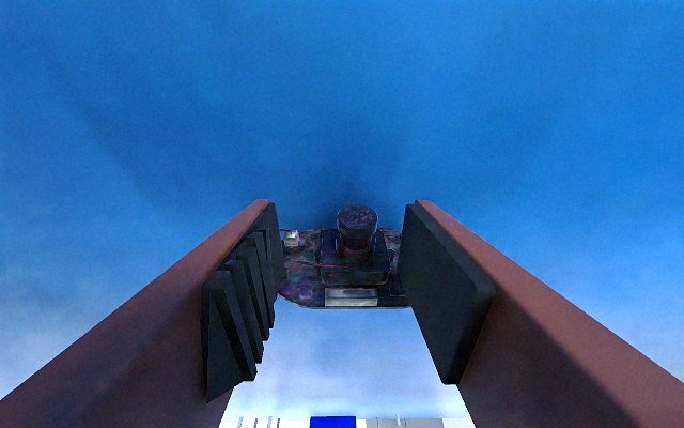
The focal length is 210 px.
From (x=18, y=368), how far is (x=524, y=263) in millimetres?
687

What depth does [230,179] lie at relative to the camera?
0.268 feet

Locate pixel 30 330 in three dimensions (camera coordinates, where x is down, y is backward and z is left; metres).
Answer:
(0.112, -0.203, 0.302)

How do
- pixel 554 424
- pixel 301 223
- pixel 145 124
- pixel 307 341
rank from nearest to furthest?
1. pixel 554 424
2. pixel 145 124
3. pixel 301 223
4. pixel 307 341

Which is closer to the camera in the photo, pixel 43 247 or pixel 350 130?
pixel 350 130

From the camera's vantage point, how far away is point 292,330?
8.36 inches

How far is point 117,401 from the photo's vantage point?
1.9 centimetres

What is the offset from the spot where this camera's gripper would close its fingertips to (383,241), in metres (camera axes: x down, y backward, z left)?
(0.003, -0.017, -0.016)

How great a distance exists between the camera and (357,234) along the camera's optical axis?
0.222 ft

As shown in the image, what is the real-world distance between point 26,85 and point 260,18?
2.77 inches

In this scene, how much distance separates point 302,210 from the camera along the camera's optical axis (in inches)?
3.70

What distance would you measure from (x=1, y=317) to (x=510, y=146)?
0.382 metres

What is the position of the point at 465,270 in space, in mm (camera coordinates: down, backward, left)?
(9, -35, -20)

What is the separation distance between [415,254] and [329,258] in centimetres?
3.3

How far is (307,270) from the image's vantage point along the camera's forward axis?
3.24 inches

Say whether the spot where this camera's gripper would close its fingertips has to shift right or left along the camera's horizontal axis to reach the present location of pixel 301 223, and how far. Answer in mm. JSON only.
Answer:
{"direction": "left", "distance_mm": 19}

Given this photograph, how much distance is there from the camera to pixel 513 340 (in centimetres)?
2.8

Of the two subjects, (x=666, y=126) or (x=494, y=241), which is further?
(x=494, y=241)

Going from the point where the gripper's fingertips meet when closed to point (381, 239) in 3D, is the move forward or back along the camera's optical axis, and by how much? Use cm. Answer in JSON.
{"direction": "forward", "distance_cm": 1.8}

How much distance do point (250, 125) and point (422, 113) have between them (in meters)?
0.055

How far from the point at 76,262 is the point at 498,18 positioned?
0.218 meters

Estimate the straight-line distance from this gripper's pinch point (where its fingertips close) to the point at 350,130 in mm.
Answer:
36

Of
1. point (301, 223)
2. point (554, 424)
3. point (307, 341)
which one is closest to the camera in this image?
point (554, 424)

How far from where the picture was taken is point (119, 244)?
0.110 meters

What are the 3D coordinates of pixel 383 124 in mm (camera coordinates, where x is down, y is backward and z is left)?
(-29, -67, -13)

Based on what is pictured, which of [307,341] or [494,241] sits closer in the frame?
[494,241]

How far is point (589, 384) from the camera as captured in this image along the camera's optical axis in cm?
2.0
